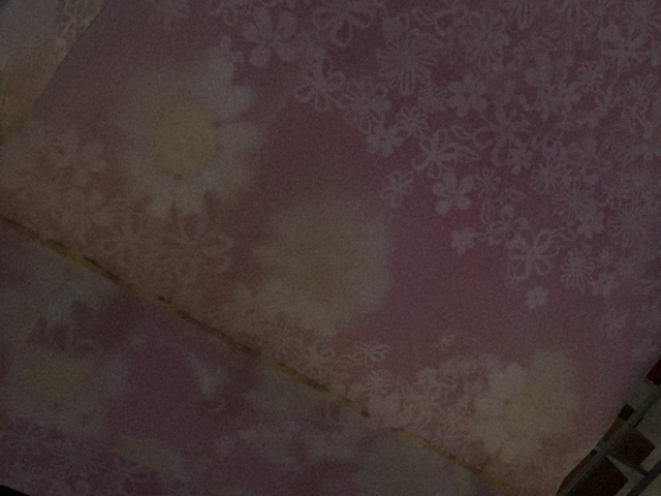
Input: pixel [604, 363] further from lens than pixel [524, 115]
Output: yes
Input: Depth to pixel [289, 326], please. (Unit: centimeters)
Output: 65.0 centimeters
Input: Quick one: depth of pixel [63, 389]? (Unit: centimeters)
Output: 63.2 centimeters
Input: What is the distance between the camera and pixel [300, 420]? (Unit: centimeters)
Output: 69.1 centimeters
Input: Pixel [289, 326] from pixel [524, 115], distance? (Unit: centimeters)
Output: 39.7 centimeters
